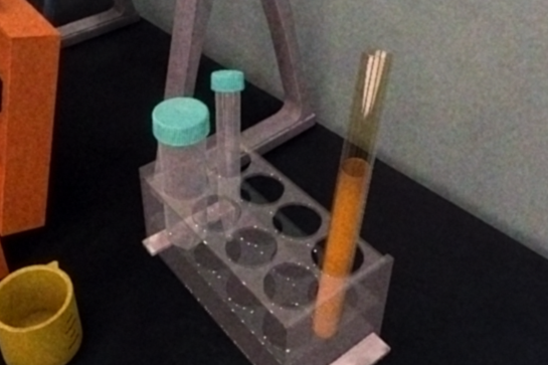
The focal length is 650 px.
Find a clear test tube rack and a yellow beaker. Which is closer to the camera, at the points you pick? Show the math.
Clear test tube rack: pixel (341, 338), depth ≈ 36.7 cm
Yellow beaker: pixel (28, 314), depth ≈ 41.9 cm
Compare the depths: 36.7 < 41.9
Closer to the camera: clear test tube rack
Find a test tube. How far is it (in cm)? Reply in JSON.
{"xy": [365, 93], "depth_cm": 34.0}
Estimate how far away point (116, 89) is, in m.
0.646
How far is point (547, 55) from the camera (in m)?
0.424
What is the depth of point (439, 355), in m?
0.402
